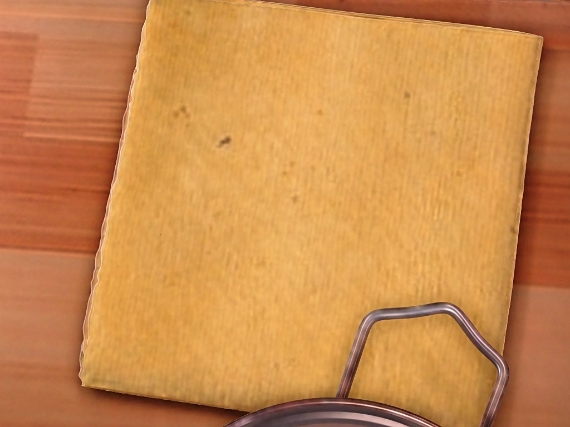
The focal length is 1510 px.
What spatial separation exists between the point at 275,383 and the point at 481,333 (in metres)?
0.051

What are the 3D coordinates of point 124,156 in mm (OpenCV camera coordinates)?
(-41, -14, 382)

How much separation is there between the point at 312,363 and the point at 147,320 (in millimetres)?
42

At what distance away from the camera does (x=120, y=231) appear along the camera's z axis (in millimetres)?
376

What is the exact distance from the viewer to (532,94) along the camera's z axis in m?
0.381

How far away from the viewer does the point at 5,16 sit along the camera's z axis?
404 mm

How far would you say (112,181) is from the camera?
15.17 inches

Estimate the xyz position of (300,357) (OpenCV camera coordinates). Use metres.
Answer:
(0.004, 0.035, 0.363)

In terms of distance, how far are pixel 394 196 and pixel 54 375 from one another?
0.095 metres

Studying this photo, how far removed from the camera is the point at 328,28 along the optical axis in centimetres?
38.9

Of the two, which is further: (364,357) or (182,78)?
(182,78)

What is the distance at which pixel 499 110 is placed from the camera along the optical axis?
37.9 centimetres

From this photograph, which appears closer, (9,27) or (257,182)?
(257,182)

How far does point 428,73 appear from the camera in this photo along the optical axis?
1.258 feet

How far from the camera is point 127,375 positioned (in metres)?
0.365

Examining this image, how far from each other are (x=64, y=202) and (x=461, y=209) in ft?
0.333
